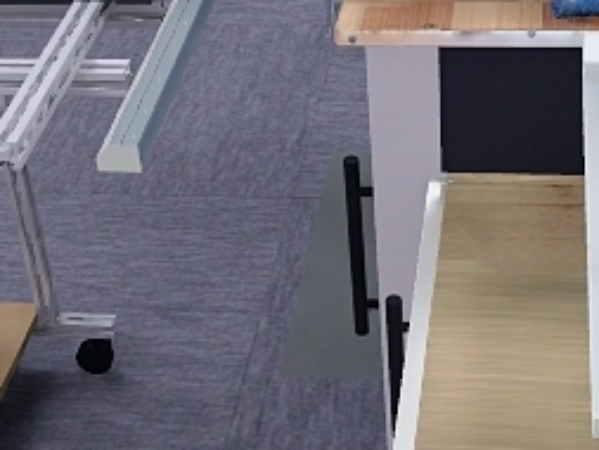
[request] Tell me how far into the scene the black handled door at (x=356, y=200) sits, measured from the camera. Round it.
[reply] approximately 3 feet
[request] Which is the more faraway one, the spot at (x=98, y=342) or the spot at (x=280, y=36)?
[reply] the spot at (x=280, y=36)
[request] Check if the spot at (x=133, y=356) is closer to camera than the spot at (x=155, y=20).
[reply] no
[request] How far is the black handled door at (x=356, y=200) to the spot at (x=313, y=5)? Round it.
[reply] approximately 4 feet
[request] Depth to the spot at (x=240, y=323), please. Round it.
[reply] approximately 5 feet
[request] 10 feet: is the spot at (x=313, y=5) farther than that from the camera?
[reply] no
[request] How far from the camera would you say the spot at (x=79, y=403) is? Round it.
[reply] approximately 5 feet
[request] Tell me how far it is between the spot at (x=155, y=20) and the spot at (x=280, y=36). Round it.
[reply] approximately 4 feet
